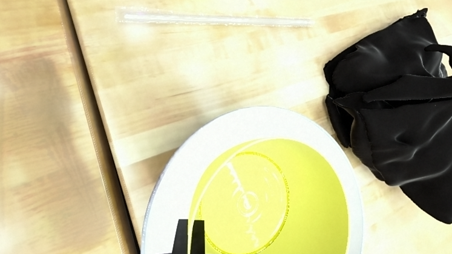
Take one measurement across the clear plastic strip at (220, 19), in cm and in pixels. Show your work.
Real span ~ 24.4 cm
Edge pixels: (115, 14), (313, 25)
Apparent span = sqrt((313 - 115)**2 + (25 - 14)**2) = 198 px
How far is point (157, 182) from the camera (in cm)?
11.6
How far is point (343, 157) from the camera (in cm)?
15.4
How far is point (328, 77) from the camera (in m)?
0.249
